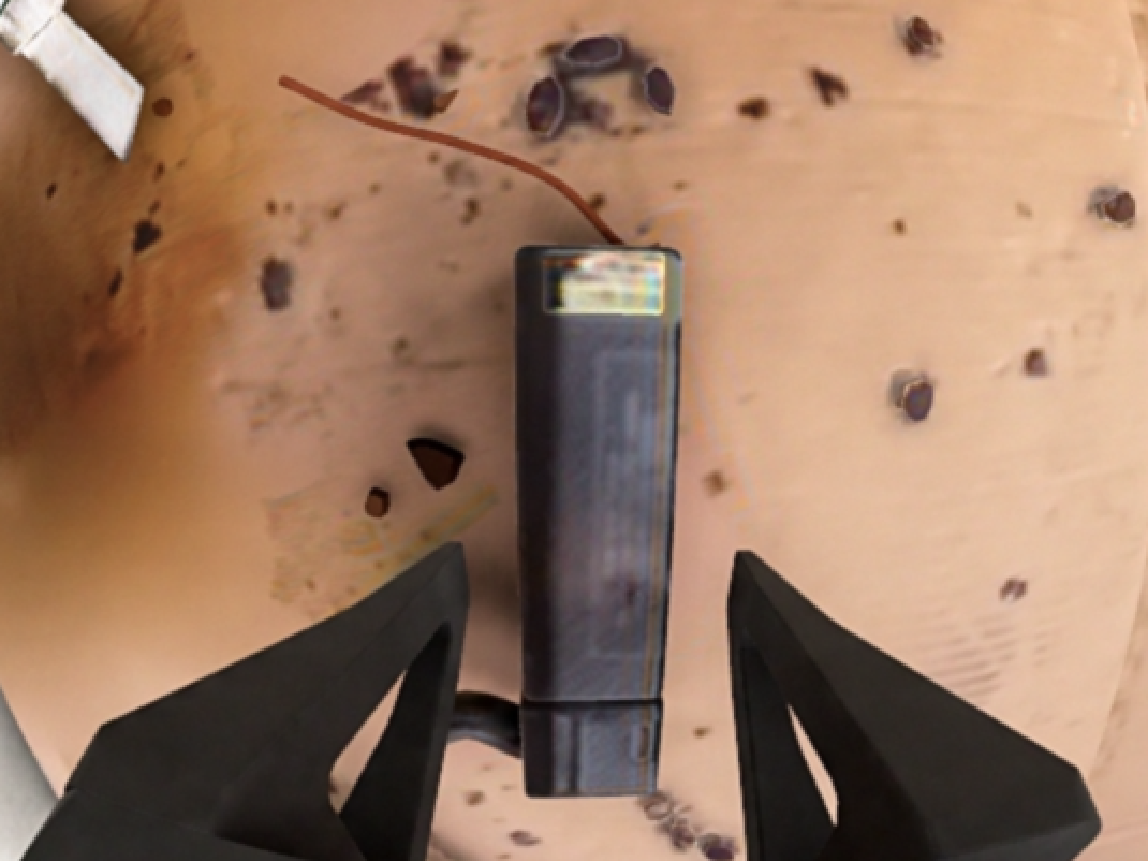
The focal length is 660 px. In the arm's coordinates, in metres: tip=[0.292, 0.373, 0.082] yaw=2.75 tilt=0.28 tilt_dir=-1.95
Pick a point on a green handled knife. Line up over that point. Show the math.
Green handled knife: pixel (37, 16)
Where the gripper would land: (602, 525)
Gap right in the picture ≈ -0.161 m
Gap up in the picture ≈ 0.140 m
Picture right, in the arm's axes = (cos(yaw), sin(yaw)) = (cos(2.75), sin(2.75)) = (-0.924, 0.382)
Picture up, in the arm's axes = (-sin(yaw), cos(yaw)) = (-0.382, -0.924)
Move = gap right × picture right + gap up × picture up = -0.161 × (-0.924, 0.382) + 0.140 × (-0.382, -0.924) = (0.095, -0.191) m
Target = tip + move = (0.292, 0.373) + (0.095, -0.191) = (0.387, 0.182) m
Length of the move = √(0.095² + (-0.191)²) = 0.213 m
Lined up before moving (within 0.02 m)? 0.213 ≥ 0.02, so no
